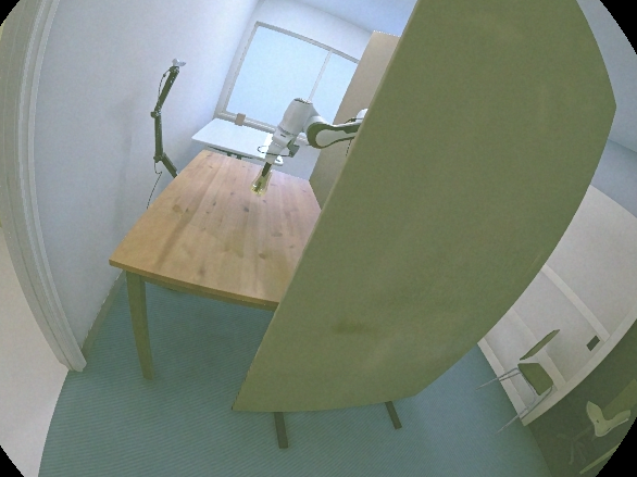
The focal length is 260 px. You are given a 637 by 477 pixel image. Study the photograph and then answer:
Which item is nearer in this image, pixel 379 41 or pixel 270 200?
pixel 270 200

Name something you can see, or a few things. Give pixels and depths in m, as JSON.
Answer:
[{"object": "panel", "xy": [467, 60], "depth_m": 0.362}]

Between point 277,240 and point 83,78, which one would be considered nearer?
point 83,78

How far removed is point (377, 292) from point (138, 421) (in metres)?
1.089

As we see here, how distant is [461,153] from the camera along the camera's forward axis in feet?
1.562

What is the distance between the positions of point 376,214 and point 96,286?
1240mm

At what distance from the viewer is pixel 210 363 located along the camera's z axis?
3.649ft

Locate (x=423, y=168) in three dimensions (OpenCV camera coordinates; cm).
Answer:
(21.2, -13.9, 47.9)

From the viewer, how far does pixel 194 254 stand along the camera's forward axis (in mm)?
671

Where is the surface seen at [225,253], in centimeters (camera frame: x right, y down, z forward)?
(-27.8, 4.6, 73.7)

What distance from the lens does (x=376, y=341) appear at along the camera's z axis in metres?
0.797

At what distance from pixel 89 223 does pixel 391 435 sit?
1.791 meters

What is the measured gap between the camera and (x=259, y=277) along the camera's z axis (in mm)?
713

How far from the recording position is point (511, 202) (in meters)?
0.592

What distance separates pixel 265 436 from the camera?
2.969 ft

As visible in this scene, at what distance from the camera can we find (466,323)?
0.916 metres

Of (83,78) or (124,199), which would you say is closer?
(83,78)

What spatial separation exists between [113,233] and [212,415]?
989 millimetres
